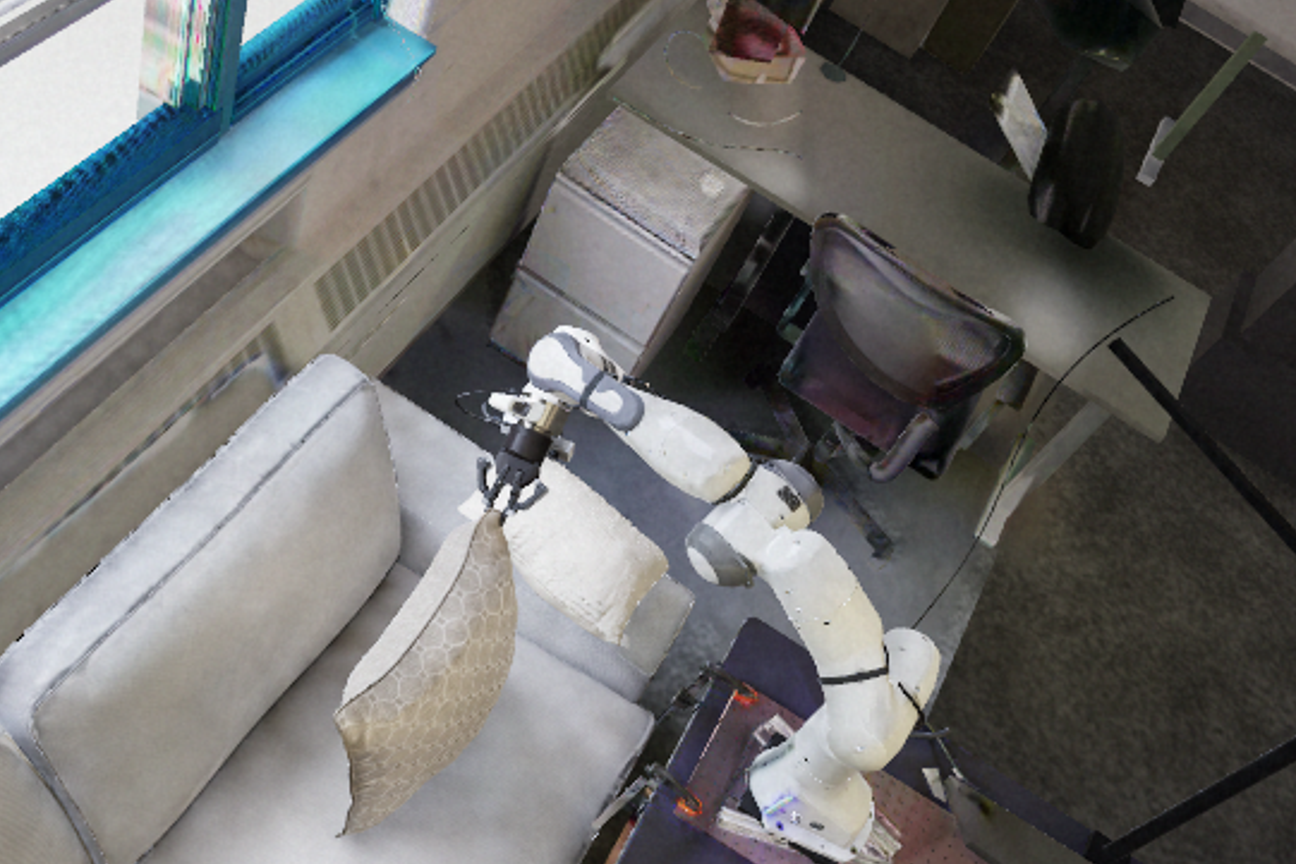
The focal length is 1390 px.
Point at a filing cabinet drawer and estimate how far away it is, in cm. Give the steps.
Location: (590, 240)
Endpoints: (539, 224), (673, 306)
Apparent size = sqrt((673 - 539)^2 + (306 - 224)^2) = 157 px
Real size: about 37.9 cm
Distance = focal length * real size / apparent size = 1390 * 37.9 / 157 = 335.5 cm
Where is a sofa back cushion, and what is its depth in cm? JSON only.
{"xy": [154, 640], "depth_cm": 215.3}
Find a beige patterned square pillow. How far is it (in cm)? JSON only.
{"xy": [408, 709], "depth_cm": 212.6}
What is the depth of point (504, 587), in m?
2.32
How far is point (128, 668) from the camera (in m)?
2.11
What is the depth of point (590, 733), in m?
2.69
